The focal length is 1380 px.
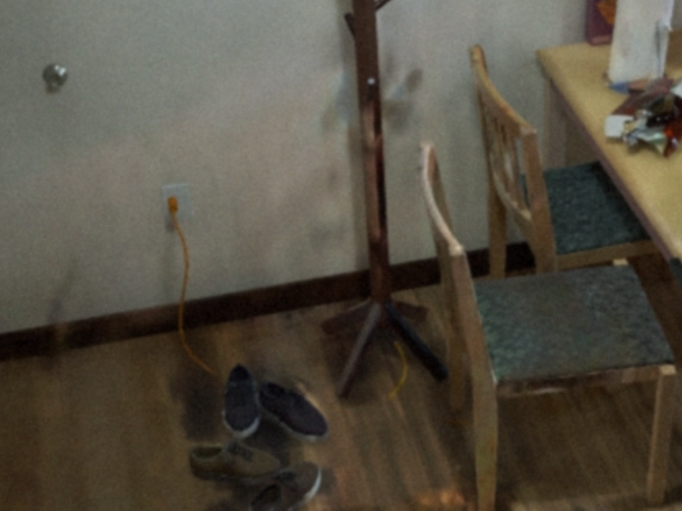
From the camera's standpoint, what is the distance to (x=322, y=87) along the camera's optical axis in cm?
379.5

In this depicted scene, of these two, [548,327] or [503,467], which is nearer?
[548,327]

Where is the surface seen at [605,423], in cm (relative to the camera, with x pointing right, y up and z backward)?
(71.9, -45.6, -371.2)

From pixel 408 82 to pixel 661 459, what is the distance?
124.8 cm

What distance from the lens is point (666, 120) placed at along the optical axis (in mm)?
3359

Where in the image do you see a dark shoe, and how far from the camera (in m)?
(271, 503), 3.522 m

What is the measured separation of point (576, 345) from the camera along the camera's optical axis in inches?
127.79

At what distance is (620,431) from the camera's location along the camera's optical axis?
144.99 inches

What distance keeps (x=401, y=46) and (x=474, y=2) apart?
22.9 cm

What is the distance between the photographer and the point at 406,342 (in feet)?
12.719

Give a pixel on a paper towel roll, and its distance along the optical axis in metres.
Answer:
(630, 61), 3.558 metres

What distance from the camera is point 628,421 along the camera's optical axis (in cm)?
371.1

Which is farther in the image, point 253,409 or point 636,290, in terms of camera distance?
point 253,409

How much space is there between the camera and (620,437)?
3663 mm

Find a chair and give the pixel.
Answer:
(538, 349)

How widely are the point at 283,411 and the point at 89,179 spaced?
0.825 m

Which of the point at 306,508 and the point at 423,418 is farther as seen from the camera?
the point at 423,418

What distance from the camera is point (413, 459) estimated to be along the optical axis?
365.2 cm

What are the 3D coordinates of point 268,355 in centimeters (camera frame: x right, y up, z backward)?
(-21.0, -29.2, -403.5)

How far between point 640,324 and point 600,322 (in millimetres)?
96
